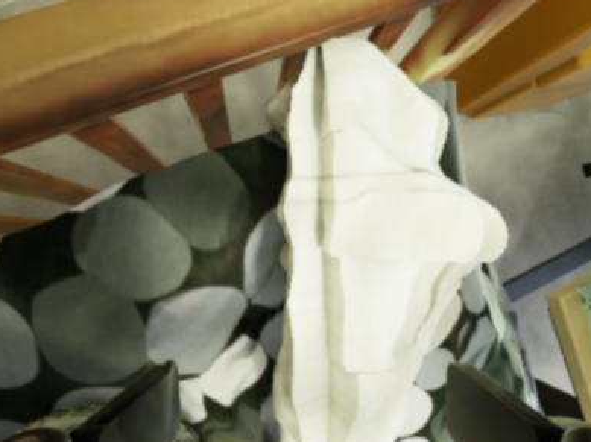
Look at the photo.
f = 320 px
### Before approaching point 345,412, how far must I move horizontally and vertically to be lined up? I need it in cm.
right: 2.7 cm, down: 7.6 cm

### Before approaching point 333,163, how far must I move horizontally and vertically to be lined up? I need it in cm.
right: 1.6 cm, up: 9.9 cm

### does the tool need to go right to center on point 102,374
nope

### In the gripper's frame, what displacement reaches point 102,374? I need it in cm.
left: 17.9 cm, down: 6.6 cm, forward: 16.2 cm

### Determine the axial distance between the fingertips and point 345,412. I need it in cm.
~11.7 cm

